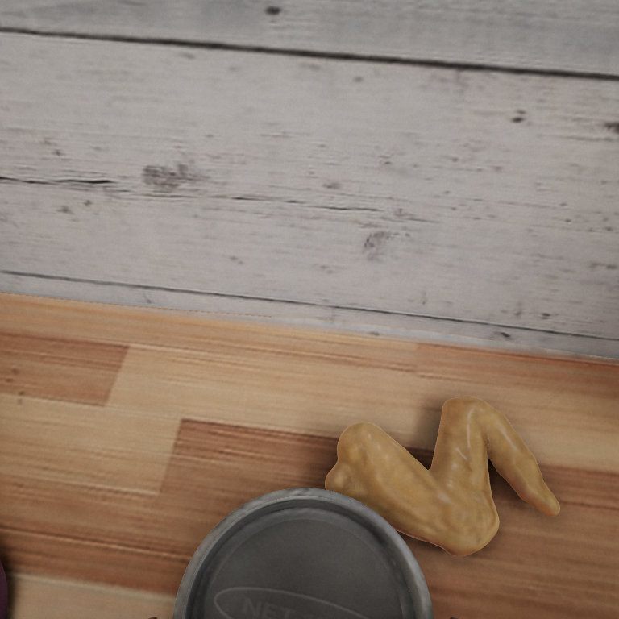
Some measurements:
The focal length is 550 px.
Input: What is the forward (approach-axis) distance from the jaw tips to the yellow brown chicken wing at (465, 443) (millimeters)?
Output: 53 millimeters
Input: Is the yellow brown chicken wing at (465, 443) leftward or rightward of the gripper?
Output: right
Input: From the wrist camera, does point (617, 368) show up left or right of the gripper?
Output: right
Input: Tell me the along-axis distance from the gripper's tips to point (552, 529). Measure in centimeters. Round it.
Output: 4 centimeters
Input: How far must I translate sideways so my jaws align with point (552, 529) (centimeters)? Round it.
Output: right: 8 centimeters
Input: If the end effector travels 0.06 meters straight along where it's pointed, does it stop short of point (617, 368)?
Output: yes
